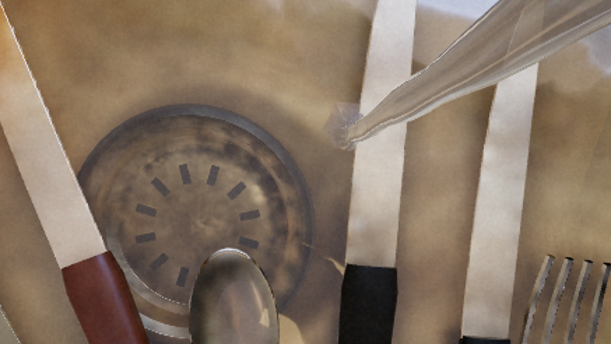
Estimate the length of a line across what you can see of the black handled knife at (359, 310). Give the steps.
Physical size ≈ 1.5 cm
Endpoints: (339, 309), (395, 314)
Apparent size = √((395 - 339)² + (314 - 309)²) = 56 px
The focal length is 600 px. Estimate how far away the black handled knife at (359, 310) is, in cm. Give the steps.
Depth = focal length × physical size / apparent size = 600 × 1.5 / 56 = 16.1 cm
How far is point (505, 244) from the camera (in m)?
0.166
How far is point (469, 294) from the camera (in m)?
0.166
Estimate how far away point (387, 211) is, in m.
0.165
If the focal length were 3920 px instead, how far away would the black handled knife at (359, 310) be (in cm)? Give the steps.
Depth = focal length × physical size / apparent size = 3920 × 1.5 / 56 = 105.0 cm
